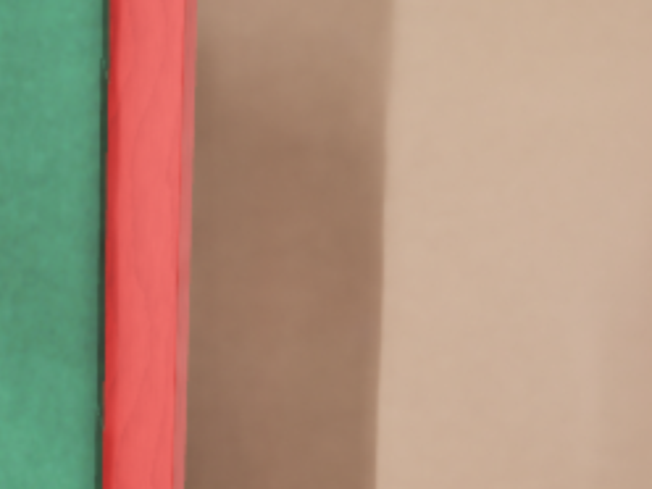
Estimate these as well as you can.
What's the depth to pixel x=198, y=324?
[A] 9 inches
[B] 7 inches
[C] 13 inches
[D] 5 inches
C
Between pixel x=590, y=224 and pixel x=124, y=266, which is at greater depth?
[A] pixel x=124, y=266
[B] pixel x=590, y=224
B
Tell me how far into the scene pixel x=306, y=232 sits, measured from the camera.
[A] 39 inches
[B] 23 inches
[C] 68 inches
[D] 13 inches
D
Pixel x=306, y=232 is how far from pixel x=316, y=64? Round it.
2 inches.
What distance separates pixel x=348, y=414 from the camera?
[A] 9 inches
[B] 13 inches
B
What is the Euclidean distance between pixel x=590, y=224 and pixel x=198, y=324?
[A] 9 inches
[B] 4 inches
B
